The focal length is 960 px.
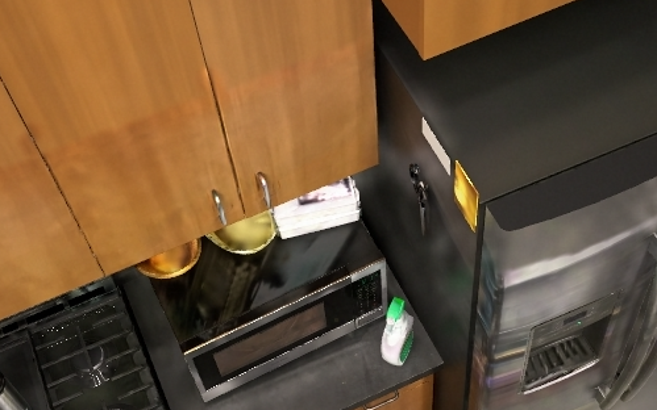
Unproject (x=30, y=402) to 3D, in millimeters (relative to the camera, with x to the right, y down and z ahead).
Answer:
(-761, 507, 2451)

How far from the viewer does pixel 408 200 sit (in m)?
2.247

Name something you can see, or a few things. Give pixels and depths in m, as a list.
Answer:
- steel thermos (13,404): 2.323 m
- fridge (595,218): 1.758 m
- cabinet door (279,101): 1.957 m

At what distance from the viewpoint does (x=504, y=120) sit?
185.6 centimetres

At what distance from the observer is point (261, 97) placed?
1924 millimetres

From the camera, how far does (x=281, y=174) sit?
214.9 centimetres

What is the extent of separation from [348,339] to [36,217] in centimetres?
99.0

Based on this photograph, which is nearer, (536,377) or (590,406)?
(536,377)

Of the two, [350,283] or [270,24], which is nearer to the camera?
[270,24]

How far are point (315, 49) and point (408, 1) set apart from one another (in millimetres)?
273

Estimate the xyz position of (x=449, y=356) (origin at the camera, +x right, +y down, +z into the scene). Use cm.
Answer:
(30.9, 38.8, 246.0)

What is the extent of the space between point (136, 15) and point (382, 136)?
0.791 m

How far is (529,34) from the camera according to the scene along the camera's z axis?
6.485ft

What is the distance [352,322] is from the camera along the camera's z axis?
8.327 ft

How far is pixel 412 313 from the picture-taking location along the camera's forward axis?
2619mm

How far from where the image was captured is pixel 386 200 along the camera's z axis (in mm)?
2473

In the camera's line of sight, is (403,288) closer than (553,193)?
No

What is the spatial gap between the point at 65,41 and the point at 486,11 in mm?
727
